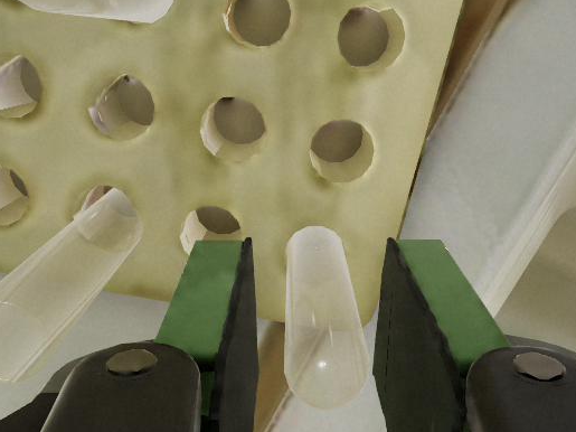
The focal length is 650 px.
* **closest to lens, the spot at 213,300 or the spot at 2,144:** The spot at 213,300
* **distance between the clear tube at 331,383 and the spot at 446,175:** 8.1 cm
* **depth reading for the spot at 167,36:** 11.8 cm
* **distance between the spot at 213,300 and the translucent tube at 3,343:** 3.2 cm
* **depth at the translucent tube at 3,343:** 8.8 cm
